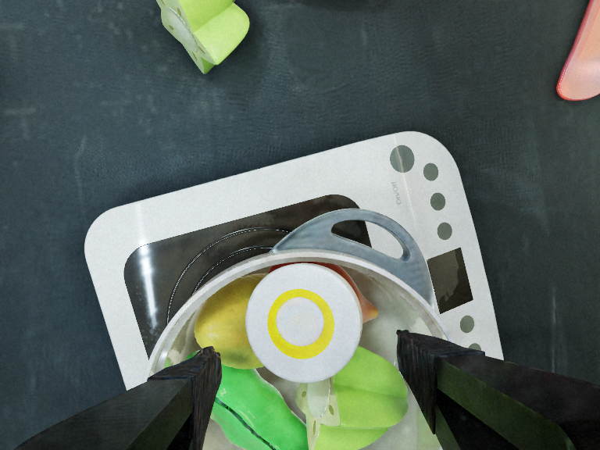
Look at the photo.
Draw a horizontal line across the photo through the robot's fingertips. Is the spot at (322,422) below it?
yes
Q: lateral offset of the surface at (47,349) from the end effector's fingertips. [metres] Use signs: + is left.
0.133
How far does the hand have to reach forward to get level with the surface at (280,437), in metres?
0.025
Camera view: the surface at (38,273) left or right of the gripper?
left
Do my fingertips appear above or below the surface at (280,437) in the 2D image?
above
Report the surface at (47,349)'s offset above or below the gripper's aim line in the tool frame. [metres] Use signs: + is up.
-0.058
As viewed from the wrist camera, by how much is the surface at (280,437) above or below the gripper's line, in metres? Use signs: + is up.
-0.061
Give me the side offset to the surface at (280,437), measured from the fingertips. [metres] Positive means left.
0.010
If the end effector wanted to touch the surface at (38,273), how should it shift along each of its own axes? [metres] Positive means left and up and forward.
0.135, -0.019, 0.101
